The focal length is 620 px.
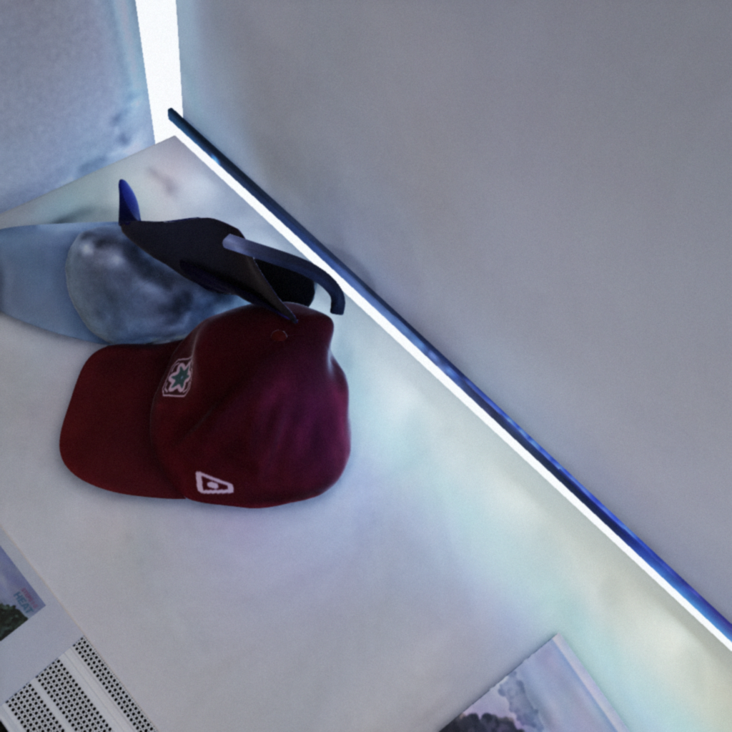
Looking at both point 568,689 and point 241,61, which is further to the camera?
point 241,61

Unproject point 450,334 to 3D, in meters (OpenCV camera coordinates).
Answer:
(0.084, -0.031, 0.619)

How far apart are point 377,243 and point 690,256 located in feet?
1.004

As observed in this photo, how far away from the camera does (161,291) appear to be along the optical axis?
1.987 feet

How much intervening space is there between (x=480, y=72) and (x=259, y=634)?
47.3 centimetres

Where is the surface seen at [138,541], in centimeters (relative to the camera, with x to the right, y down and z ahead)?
(-20.0, 15.4, 54.5)

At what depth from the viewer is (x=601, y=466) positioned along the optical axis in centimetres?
56.5

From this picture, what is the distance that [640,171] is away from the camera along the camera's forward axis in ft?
1.265

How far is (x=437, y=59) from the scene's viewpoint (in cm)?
45.0

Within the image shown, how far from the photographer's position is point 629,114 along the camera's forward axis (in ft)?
1.217

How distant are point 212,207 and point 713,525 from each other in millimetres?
618

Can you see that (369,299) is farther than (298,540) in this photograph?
Yes

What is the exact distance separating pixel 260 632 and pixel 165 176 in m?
0.538

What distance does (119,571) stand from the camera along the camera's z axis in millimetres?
530

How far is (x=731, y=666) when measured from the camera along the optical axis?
586 mm

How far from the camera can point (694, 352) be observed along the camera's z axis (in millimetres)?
429
